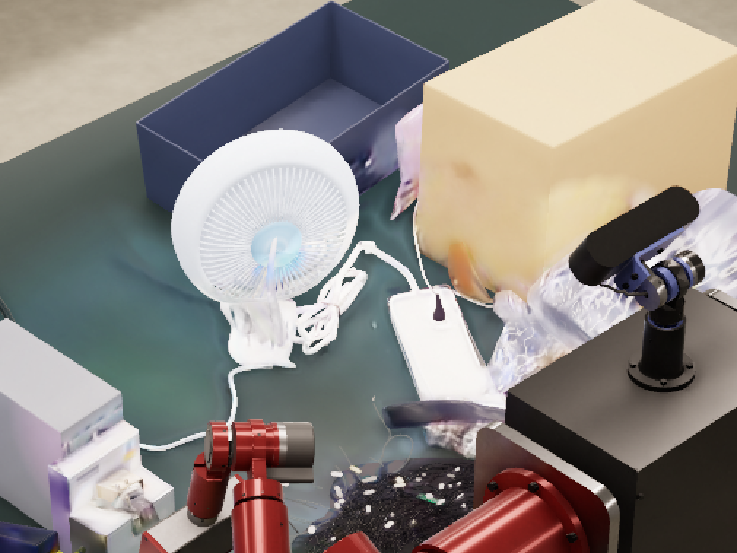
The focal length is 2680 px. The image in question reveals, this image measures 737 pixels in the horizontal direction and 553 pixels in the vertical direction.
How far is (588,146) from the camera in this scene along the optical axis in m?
3.765

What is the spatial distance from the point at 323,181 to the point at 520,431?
992 millimetres

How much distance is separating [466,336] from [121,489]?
63.0 centimetres

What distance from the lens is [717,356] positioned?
2.834 meters

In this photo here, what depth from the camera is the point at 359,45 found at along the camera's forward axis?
4335mm

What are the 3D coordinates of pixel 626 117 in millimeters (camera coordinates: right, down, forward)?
(365, -225, 3798)

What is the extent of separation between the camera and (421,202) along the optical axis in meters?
3.956

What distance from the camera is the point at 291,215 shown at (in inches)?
146.48

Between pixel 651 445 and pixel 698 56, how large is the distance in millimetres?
1313

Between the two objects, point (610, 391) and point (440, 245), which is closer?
point (610, 391)

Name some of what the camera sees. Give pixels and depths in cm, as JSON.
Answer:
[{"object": "light grey box", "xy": [99, 490], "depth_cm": 340.5}, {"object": "white desk fan", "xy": [292, 197], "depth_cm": 370.8}]

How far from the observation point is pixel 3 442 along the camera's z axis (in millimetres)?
3460

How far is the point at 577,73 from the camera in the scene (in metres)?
3.870

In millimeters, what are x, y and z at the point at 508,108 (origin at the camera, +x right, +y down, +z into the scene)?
(198, -237, 3790)

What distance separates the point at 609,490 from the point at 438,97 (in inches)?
49.38

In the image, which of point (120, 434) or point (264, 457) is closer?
point (264, 457)

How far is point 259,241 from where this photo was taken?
372.1cm

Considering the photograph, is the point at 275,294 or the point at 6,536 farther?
the point at 275,294
